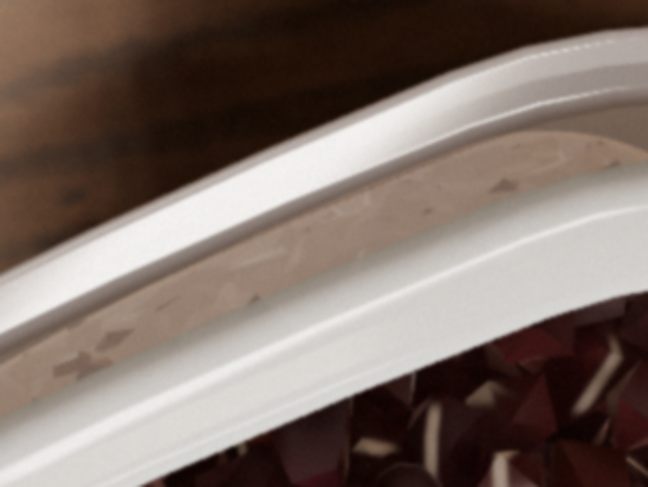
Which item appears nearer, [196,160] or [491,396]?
[491,396]

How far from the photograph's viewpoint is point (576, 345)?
0.129 meters

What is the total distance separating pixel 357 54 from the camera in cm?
15.1

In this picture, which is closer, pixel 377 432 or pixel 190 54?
pixel 377 432

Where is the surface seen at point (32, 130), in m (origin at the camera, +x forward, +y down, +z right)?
(0.152, -0.011, -0.027)

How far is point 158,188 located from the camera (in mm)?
154

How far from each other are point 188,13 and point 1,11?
0.056 feet

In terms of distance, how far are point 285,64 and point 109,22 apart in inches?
0.66

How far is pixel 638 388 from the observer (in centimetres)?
12.2

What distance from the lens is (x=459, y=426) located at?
0.121 meters

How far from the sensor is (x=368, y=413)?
123 millimetres

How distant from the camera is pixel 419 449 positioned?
122mm

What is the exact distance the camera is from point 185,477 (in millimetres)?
132

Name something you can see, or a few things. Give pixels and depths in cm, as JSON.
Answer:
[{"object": "clear plastic container", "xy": [557, 188], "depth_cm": 7.8}]

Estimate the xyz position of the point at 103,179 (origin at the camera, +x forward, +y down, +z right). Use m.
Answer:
(0.154, -0.006, -0.021)
